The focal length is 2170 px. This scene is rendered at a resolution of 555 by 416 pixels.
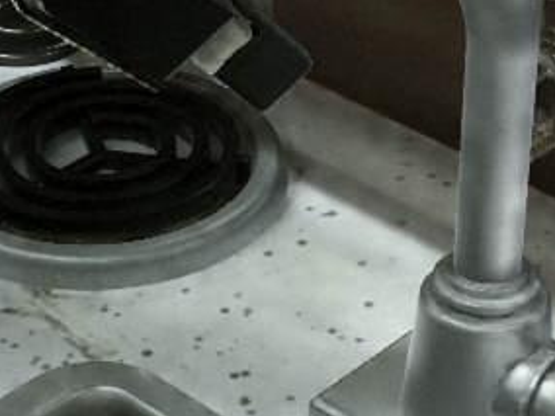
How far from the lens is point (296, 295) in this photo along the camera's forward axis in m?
0.731

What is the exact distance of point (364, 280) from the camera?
2.420ft

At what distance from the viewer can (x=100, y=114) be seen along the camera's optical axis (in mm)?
794

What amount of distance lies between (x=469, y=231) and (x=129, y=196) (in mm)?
182

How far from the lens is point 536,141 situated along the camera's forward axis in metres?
0.693

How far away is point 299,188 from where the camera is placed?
784 millimetres

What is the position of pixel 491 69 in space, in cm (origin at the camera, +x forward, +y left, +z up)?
(57.1, -5.6, 3.7)

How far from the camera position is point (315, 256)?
0.749m

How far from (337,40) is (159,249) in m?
0.135

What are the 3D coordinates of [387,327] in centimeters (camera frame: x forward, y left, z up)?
(71.6, -3.6, -3.9)

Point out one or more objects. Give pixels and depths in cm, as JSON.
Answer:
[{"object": "faucet", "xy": [507, 114], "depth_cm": 57.8}]

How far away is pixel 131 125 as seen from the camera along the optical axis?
79.1cm

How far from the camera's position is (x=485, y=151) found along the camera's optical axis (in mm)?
585
